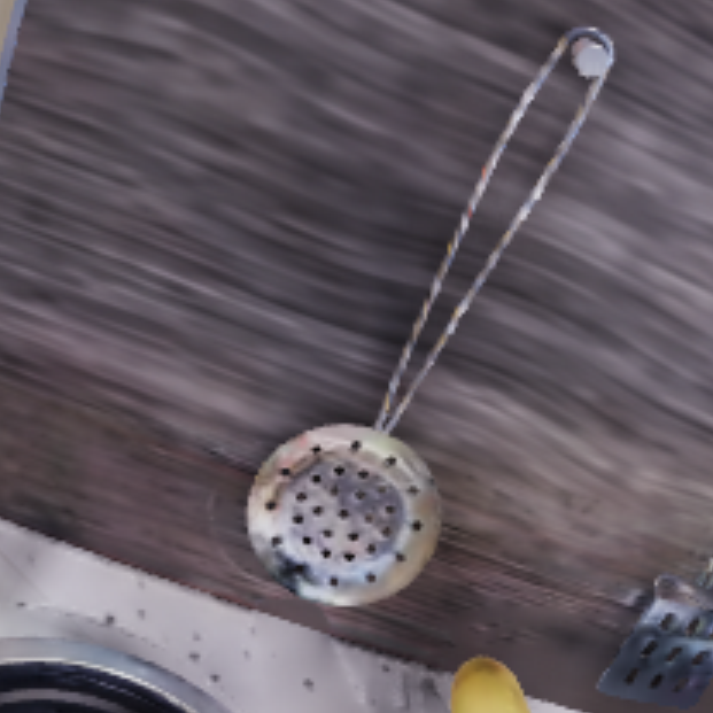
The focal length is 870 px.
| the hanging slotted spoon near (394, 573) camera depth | 235 millimetres |
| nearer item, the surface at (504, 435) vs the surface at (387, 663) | The surface at (504, 435) |
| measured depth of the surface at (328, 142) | 195 millimetres |
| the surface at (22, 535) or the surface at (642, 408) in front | The surface at (642, 408) |
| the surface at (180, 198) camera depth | 206 millimetres |
